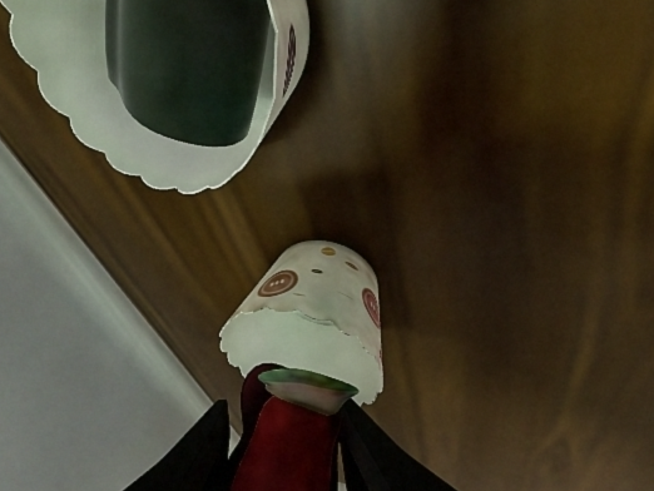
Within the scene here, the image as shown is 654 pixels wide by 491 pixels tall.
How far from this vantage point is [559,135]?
100 millimetres

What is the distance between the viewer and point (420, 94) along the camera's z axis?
100 millimetres

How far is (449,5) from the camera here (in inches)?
3.44

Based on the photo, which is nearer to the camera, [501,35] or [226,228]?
[501,35]

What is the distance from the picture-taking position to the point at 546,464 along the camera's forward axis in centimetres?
19.9

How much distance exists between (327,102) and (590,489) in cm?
26.6

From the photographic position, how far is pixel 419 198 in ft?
0.39

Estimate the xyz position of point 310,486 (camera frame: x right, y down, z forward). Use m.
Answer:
(-0.006, 0.066, 0.083)

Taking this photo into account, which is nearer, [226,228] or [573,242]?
[573,242]

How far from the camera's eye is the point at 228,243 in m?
0.15

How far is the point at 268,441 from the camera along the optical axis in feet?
0.28

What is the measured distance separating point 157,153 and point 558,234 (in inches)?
5.07

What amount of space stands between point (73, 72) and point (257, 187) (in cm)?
6.6

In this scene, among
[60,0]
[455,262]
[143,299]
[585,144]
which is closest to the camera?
[60,0]

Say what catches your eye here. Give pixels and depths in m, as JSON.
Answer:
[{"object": "red tuna sushi", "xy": [263, 470], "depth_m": 0.081}]

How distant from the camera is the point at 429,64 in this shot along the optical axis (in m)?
0.10

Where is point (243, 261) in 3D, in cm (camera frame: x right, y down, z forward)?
(-4.3, 0.9, 15.3)

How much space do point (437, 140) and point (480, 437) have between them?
0.18 meters
